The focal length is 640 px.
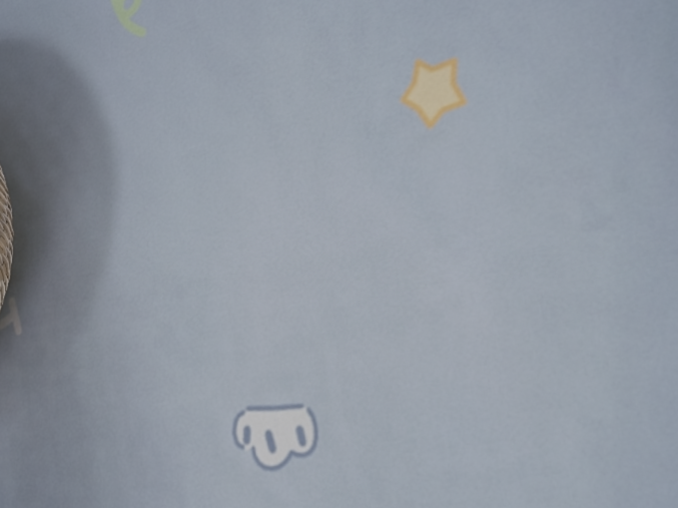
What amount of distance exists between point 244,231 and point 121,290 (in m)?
0.09

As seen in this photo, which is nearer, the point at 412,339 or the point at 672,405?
the point at 672,405

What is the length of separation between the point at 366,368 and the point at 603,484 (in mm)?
124

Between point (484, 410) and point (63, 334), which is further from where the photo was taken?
point (63, 334)

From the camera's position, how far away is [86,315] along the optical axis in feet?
1.36

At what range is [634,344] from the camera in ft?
0.91

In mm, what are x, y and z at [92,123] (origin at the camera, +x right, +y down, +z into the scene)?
(-162, -86, 436)

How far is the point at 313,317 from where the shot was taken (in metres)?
0.35

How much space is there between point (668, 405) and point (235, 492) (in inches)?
8.91

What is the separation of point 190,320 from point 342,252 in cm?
10.4

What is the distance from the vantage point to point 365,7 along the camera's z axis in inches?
14.14

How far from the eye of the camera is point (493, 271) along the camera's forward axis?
12.13 inches

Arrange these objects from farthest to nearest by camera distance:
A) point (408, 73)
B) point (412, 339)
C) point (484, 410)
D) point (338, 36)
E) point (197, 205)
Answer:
point (197, 205)
point (338, 36)
point (408, 73)
point (412, 339)
point (484, 410)

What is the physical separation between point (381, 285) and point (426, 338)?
0.04m

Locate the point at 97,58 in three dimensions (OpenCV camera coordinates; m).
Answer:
(-0.160, -0.130, 0.442)

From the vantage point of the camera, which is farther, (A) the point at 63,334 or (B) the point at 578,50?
(A) the point at 63,334

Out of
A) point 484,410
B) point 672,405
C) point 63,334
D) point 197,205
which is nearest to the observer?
point 672,405

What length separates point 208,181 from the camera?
38.9 cm

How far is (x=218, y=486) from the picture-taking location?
35.8cm

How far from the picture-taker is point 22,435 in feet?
1.40

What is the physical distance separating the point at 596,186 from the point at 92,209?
309 mm

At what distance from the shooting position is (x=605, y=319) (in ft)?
0.93

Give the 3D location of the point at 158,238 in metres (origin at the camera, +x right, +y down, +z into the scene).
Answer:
(-0.110, -0.010, 0.400)
